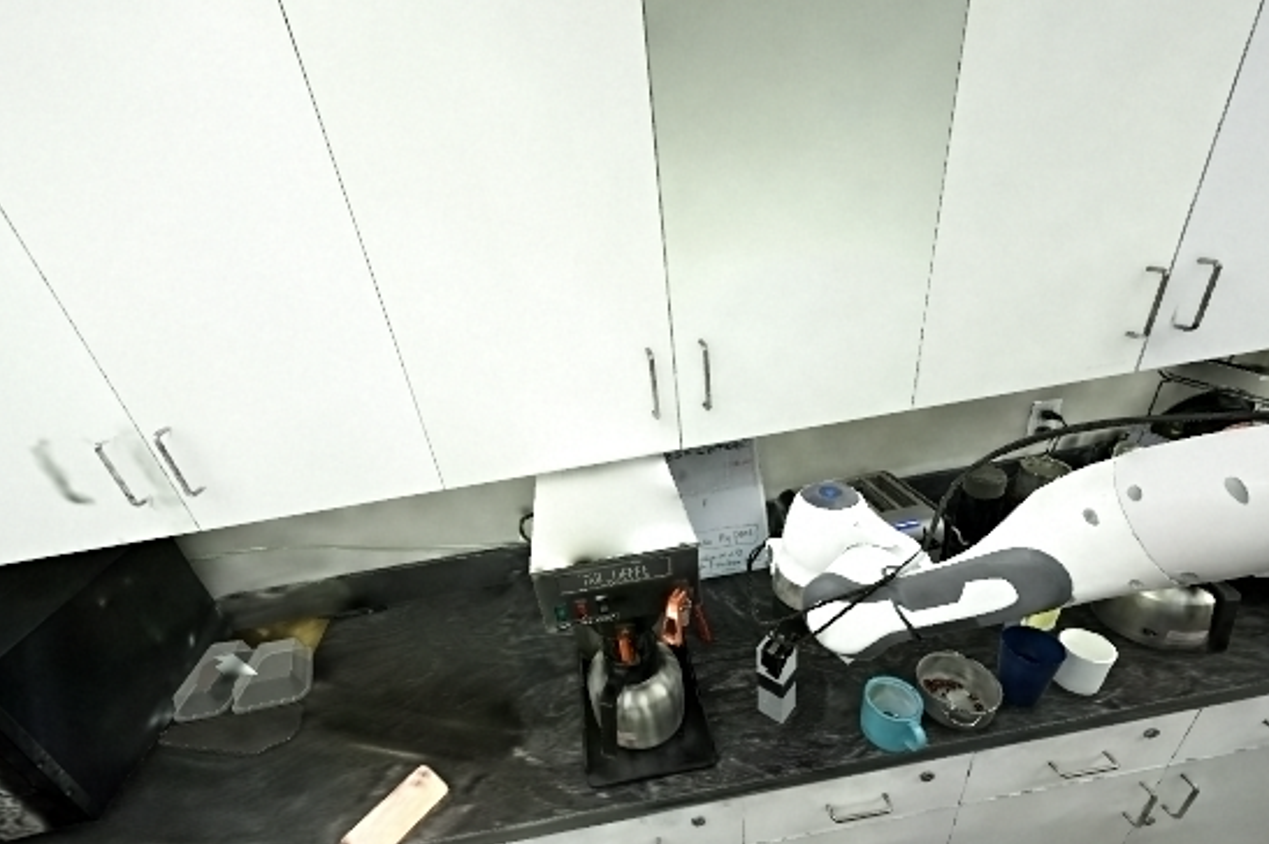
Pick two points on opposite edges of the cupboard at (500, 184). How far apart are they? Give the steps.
True size ≈ 39.4 cm
Edge pixels: (348, 198), (656, 171)
Size in pixels = sqrt((656 - 348)^2 + (198 - 171)^2) = 309 px
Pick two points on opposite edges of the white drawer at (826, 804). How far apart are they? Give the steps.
True size ≈ 39.5 cm
Edge pixels: (742, 821), (964, 778)
Size in pixels = sqrt((964 - 742)^2 + (821 - 778)^2) = 226 px
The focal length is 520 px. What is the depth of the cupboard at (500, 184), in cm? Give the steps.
Depth = focal length * true size / size in pixels = 520 * 39.4 / 309 = 66.3 cm
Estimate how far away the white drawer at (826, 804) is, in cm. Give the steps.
Depth = focal length * true size / size in pixels = 520 * 39.5 / 226 = 90.9 cm
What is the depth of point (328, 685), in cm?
111.2
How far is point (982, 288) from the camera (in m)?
0.80
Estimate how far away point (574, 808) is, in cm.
82.0
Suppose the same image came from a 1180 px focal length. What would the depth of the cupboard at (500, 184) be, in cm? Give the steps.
Depth = focal length * true size / size in pixels = 1180 * 39.4 / 309 = 150.5 cm
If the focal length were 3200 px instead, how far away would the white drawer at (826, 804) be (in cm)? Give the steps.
Depth = focal length * true size / size in pixels = 3200 * 39.5 / 226 = 559.3 cm
